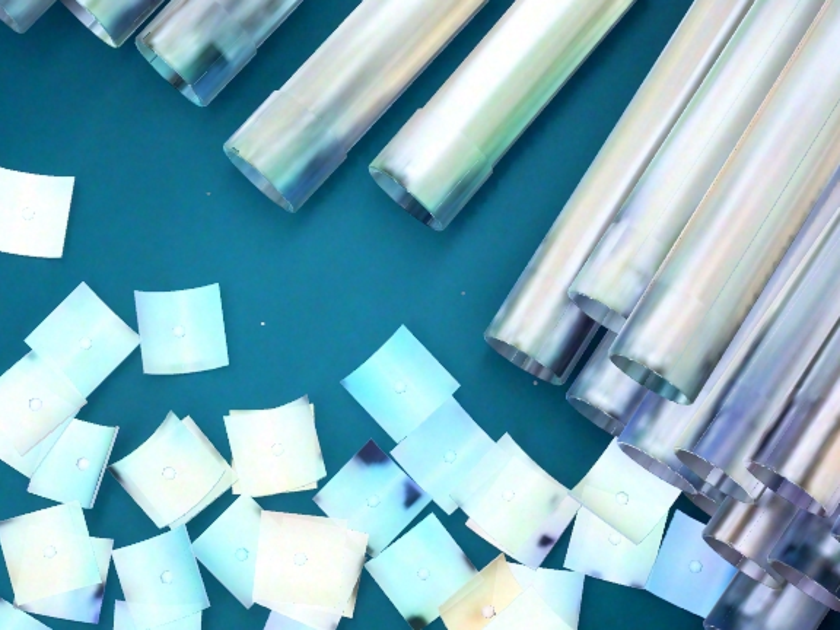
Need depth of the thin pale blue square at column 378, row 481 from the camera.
18.4 in
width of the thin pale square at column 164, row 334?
0.6 in
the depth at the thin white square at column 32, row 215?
18.8 in
